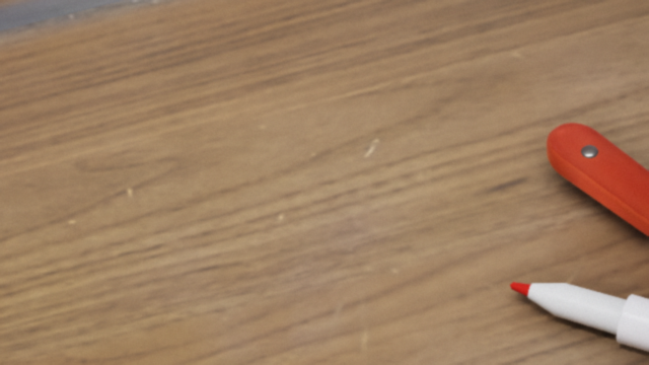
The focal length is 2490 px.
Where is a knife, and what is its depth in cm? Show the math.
Pixel: (621, 188)
Edge pixels: (590, 196), (622, 150)
Size in the image = √((622 − 590)² + (196 − 150)²) = 56 px
Actual size ≈ 1.8 cm
Depth = focal length × actual size / size in the image = 2490 × 1.8 / 56 = 80.0 cm
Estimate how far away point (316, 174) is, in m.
0.842
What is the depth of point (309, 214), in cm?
83.0
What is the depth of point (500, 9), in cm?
89.1
